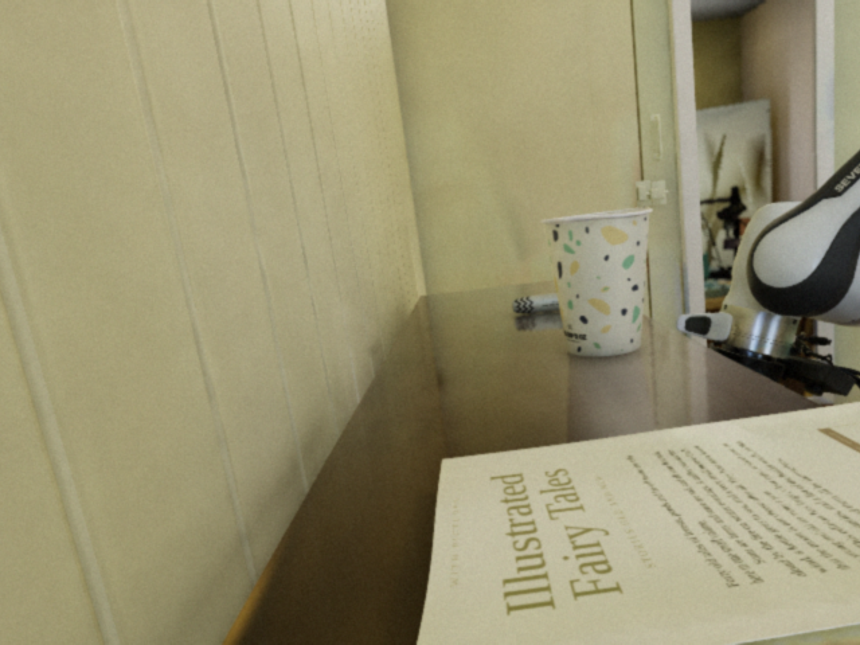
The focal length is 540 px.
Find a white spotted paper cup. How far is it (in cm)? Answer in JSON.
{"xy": [594, 269], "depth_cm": 40.6}
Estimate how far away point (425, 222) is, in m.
1.348
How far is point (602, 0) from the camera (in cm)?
126.9
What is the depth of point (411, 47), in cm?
127.2
